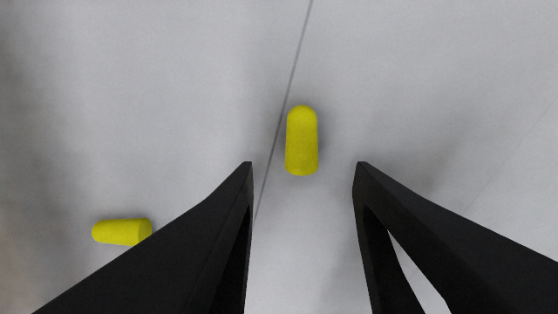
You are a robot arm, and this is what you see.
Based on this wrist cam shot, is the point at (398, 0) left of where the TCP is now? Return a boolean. false
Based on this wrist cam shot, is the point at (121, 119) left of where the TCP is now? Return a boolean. true
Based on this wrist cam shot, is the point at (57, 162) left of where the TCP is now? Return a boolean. true
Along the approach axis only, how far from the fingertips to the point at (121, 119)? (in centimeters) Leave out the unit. 1.8
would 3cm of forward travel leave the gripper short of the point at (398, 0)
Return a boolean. false
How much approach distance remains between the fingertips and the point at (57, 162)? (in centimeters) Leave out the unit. 1.8
